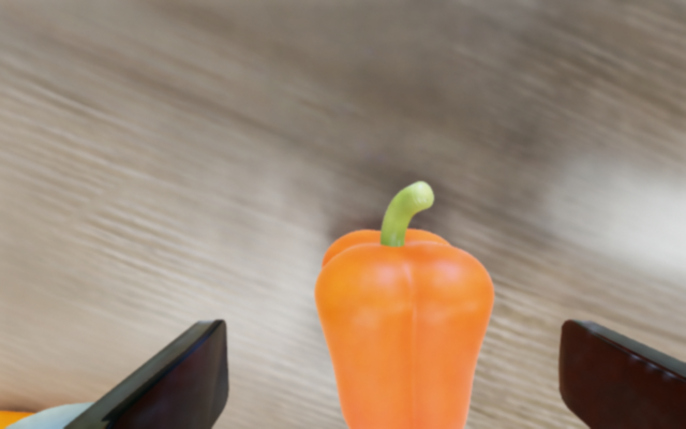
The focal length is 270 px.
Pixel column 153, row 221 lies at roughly 10.1 centimeters from the camera.
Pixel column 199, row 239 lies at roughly 10.2 centimeters from the camera.
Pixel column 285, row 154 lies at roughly 9.7 centimeters from the camera.
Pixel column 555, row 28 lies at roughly 9.1 centimeters from the camera.
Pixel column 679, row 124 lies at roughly 9.4 centimeters from the camera.
